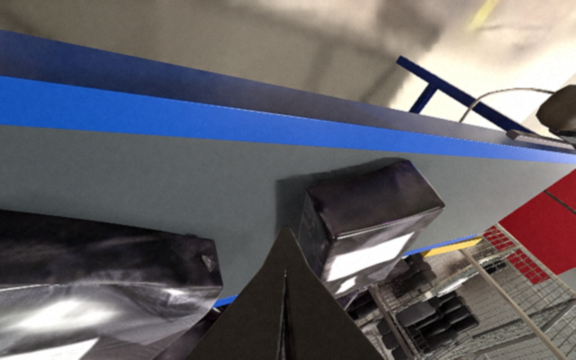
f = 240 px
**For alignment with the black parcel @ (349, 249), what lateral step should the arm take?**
95 millimetres right

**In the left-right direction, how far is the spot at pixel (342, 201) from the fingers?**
86 millimetres right

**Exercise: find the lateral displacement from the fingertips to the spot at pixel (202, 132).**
92 millimetres left

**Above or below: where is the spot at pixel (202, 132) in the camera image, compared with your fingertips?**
Above

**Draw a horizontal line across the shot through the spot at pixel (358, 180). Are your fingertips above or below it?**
Below

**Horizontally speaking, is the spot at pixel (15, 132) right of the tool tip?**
No

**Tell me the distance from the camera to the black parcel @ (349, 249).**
Approx. 363 millimetres

